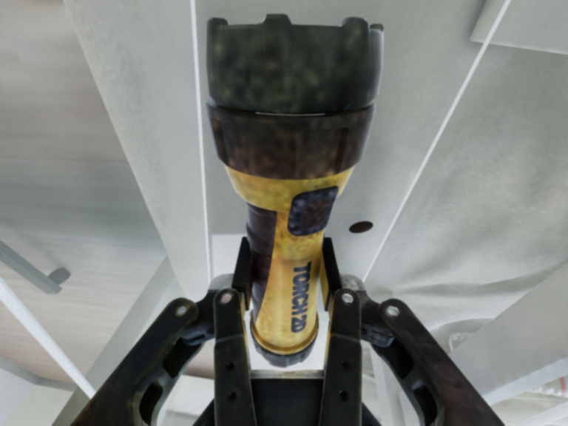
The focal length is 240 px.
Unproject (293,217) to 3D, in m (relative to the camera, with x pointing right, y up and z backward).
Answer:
(0.004, -0.002, -0.097)

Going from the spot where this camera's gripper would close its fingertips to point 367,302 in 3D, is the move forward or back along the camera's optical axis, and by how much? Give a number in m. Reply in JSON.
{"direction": "back", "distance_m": 0.040}

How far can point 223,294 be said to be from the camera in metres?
0.110

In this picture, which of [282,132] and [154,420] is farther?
[154,420]

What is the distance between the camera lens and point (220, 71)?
2.80 inches

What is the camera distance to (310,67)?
0.067 metres

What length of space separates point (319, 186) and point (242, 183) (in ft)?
0.096

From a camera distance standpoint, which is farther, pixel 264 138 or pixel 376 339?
pixel 376 339

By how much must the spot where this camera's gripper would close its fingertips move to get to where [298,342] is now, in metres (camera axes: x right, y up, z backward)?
(0.008, -0.066, -0.010)

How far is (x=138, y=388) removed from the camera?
0.273 feet

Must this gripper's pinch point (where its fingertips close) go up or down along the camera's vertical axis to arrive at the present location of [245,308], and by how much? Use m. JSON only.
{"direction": "down", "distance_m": 0.028}

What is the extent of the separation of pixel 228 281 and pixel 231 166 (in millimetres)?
61

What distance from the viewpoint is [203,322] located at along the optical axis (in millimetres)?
106

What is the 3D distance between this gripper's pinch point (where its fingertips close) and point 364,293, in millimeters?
55

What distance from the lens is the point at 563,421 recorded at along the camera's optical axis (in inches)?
12.55

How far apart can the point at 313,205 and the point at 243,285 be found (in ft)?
0.179

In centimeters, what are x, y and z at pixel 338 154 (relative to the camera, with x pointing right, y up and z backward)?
(1.9, 2.0, -8.3)

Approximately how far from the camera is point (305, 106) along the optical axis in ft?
0.235

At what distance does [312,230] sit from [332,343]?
44mm

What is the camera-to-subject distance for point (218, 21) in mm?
69

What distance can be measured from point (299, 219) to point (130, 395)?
3.27 inches

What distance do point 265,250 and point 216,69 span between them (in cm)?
7.8

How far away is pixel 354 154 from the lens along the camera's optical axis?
0.284ft

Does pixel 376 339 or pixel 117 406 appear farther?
pixel 376 339

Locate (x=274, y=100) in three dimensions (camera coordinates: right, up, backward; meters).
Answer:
(-0.003, 0.032, -0.068)
